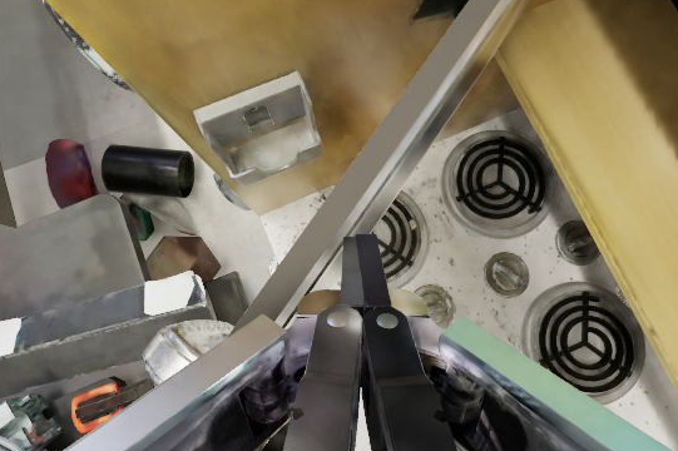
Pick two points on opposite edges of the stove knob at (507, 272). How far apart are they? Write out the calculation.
Real size ≈ 3.4 cm
Edge pixels: (504, 260), (512, 290)
Apparent size = √((512 − 504)² + (290 − 260)²) = 31 px
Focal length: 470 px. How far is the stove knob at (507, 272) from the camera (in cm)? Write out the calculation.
Depth = focal length × real size / apparent size = 470 × 3.4 / 31 = 51.5 cm
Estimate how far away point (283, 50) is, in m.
0.265
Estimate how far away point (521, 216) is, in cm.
55.5
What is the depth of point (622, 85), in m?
0.332
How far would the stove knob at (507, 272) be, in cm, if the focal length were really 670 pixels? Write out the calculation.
Depth = focal length × real size / apparent size = 670 × 3.4 / 31 = 73.5 cm
